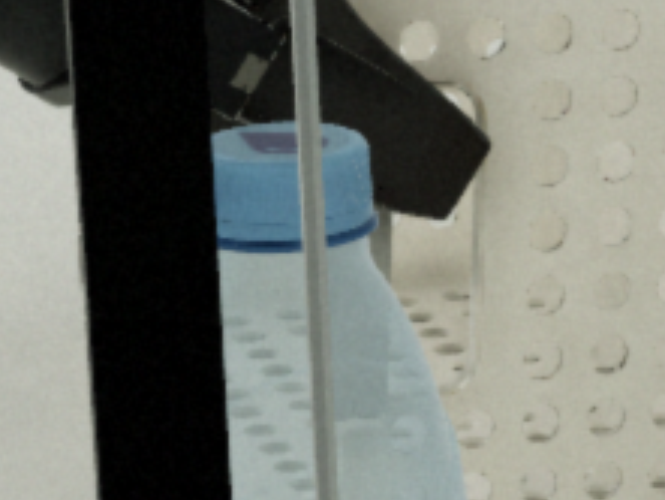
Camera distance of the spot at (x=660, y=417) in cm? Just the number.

114.5

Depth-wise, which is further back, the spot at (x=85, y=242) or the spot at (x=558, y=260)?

spot at (x=558, y=260)

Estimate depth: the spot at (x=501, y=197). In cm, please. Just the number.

100.5

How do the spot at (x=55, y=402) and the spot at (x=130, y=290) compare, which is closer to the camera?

spot at (x=130, y=290)

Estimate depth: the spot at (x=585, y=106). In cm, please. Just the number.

100.7

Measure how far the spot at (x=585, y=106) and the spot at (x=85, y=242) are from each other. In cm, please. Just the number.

57.9

